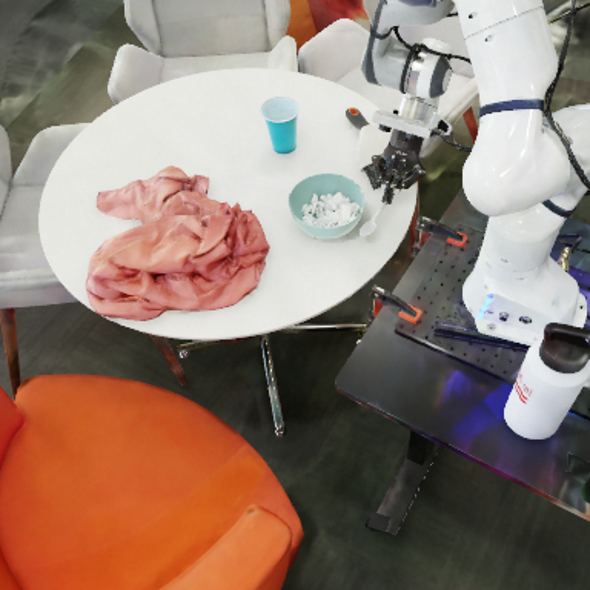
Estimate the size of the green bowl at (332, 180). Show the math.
Physical size ≈ 17.0 cm
Edges: (289, 205), (363, 205)
Apparent size = 363 − 289 = 74 px
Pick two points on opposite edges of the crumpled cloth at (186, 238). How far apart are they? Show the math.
Physical size ≈ 36.6 cm
Edges: (92, 253), (261, 227)
Apparent size = √((261 − 92)² + (253 − 227)²) = 171 px
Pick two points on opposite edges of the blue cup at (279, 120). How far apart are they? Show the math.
Physical size ≈ 13.5 cm
Edges: (279, 97), (279, 153)
Apparent size = 153 − 97 = 56 px
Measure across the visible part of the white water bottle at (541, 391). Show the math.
Physical size ≈ 8.6 cm
Edges: (516, 381), (571, 404)
Apparent size = √((571 − 516)² + (404 − 381)²) = 60 px
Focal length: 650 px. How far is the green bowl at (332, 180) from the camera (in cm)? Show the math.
Distance = focal length × physical size ÷ apparent size = 650 × 17.0 ÷ 74 = 149.3 cm
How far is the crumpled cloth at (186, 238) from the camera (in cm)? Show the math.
Distance = focal length × physical size ÷ apparent size = 650 × 36.6 ÷ 171 = 139.1 cm
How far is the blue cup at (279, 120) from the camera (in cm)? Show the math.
Distance = focal length × physical size ÷ apparent size = 650 × 13.5 ÷ 56 = 156.7 cm
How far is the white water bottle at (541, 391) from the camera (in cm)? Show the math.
Distance = focal length × physical size ÷ apparent size = 650 × 8.6 ÷ 60 = 93.2 cm
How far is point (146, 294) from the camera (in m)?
1.325
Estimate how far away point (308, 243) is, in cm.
146.7
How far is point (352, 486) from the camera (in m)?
1.895
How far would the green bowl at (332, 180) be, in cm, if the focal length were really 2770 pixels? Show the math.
Distance = focal length × physical size ÷ apparent size = 2770 × 17.0 ÷ 74 = 636.4 cm
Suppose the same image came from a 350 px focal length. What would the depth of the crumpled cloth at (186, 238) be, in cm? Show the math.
Distance = focal length × physical size ÷ apparent size = 350 × 36.6 ÷ 171 = 74.9 cm
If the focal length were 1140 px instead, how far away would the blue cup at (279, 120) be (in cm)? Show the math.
Distance = focal length × physical size ÷ apparent size = 1140 × 13.5 ÷ 56 = 274.8 cm
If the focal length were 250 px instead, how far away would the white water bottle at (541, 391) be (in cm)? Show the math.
Distance = focal length × physical size ÷ apparent size = 250 × 8.6 ÷ 60 = 35.8 cm
